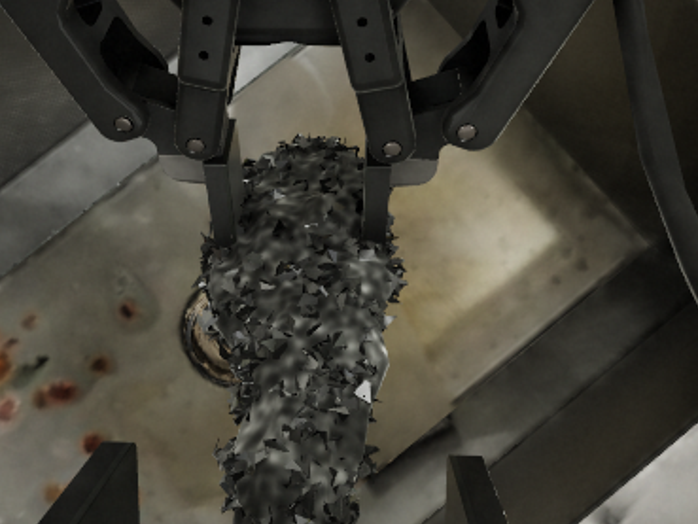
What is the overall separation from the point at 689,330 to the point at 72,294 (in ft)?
1.459

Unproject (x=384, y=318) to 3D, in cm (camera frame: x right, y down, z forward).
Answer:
(0.9, 1.5, 20.1)

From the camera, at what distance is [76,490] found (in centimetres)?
13.2

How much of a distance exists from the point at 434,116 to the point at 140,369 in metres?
0.454

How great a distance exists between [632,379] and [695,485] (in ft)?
0.480

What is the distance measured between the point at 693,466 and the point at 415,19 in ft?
1.367

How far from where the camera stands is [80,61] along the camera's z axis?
0.569 feet

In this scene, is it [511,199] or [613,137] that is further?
[511,199]

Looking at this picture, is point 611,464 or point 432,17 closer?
point 611,464

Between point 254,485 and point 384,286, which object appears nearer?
point 254,485

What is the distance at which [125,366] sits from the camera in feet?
1.925

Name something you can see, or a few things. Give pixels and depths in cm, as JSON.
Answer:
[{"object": "shaggy grey cylinder", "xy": [290, 244], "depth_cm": 21.2}]

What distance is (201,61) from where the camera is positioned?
16.9 centimetres

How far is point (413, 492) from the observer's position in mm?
554

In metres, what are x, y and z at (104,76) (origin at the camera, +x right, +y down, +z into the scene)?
(-0.059, -0.045, 0.178)

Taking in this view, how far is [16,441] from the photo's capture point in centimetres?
57.5

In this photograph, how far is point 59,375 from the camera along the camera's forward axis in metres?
0.584

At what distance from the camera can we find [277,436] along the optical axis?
16.8cm
